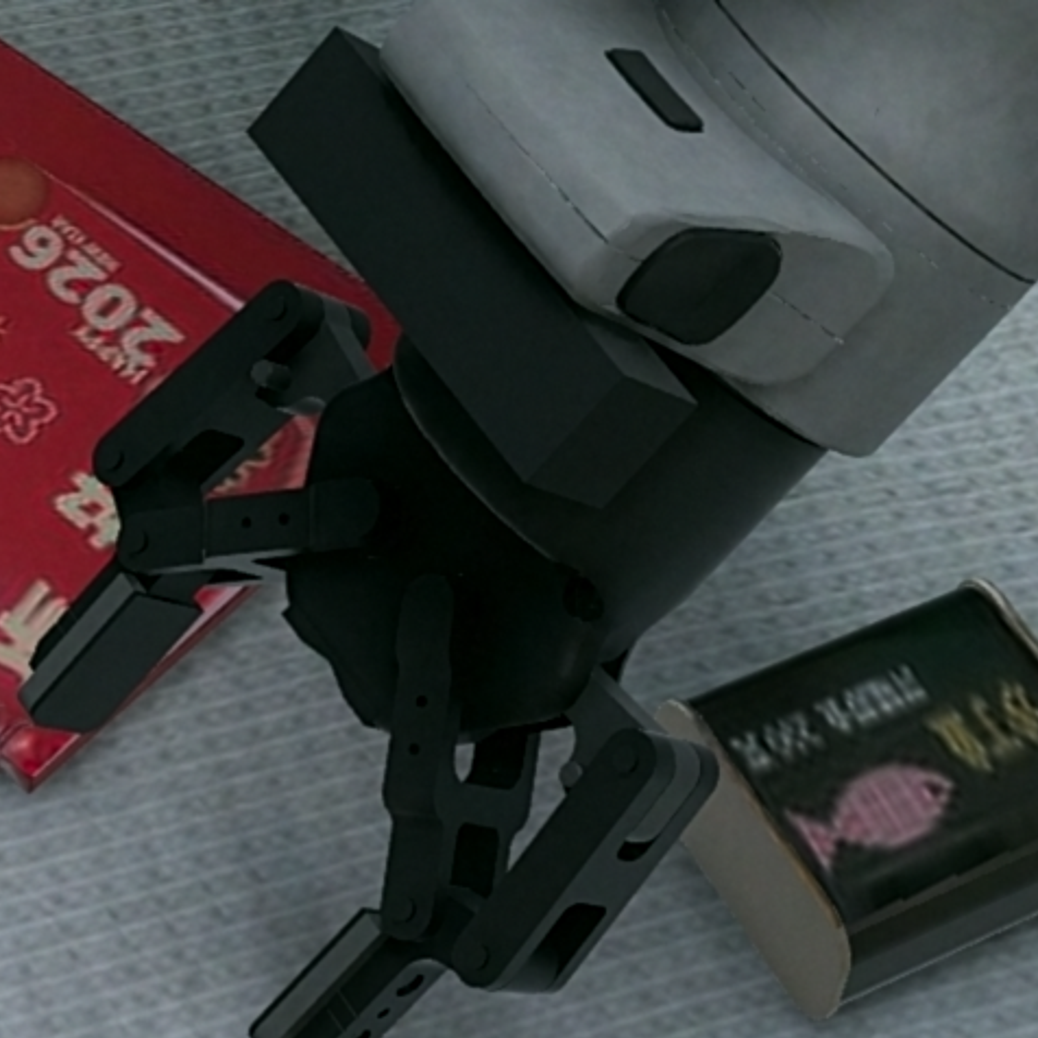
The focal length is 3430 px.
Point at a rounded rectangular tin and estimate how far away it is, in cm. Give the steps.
Pixel: (978, 805)
Endpoints: (833, 639), (974, 942)
Size in the image = sqrt((974 - 833)**2 + (942 - 639)**2) = 334 px
Actual size ~ 8.2 cm
Distance = focal length * actual size / size in the image = 3430 * 8.2 / 334 = 84.2 cm
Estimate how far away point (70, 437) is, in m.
0.867
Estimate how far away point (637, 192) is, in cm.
55.9
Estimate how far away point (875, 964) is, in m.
0.805
